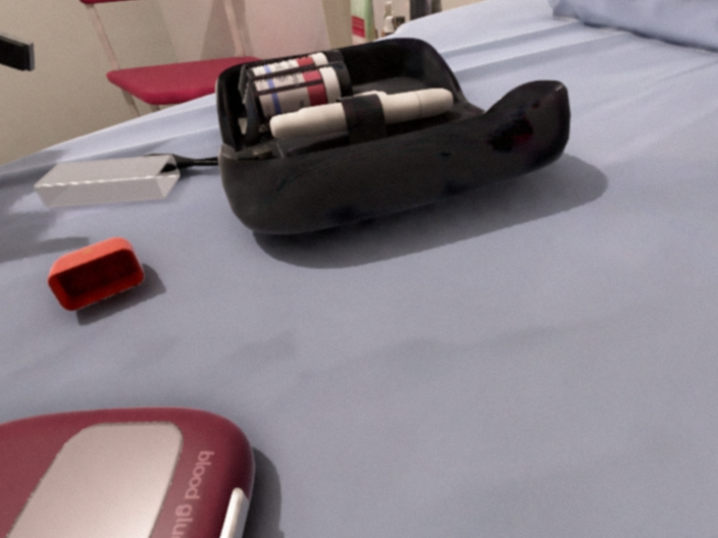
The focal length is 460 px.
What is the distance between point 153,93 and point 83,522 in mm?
1525

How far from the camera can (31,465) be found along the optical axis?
0.111 metres

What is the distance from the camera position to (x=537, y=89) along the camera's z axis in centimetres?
20.3

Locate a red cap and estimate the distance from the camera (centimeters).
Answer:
(108, 264), 18.1 centimeters

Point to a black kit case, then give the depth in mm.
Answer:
[309,198], 165 mm

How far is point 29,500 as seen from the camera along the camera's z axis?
10.5 centimetres

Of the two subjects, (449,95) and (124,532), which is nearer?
(124,532)

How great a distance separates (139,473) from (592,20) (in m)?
0.471

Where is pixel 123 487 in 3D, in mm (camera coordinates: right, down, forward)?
(-50, 46, 104)

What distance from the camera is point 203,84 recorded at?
141.3 cm

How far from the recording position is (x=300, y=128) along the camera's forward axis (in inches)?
9.36

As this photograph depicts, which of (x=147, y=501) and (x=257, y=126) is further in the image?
(x=257, y=126)

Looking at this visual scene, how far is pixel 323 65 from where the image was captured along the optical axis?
269mm

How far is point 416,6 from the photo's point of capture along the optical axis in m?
0.767

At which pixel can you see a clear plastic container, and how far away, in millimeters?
[87, 184], 226 millimeters

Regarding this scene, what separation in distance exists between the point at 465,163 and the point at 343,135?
10.7cm

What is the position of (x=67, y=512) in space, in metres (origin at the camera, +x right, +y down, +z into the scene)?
(-0.060, 0.050, 0.102)

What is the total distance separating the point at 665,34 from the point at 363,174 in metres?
0.339

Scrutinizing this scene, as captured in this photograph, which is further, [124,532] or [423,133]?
[423,133]

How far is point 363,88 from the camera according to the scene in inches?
12.62
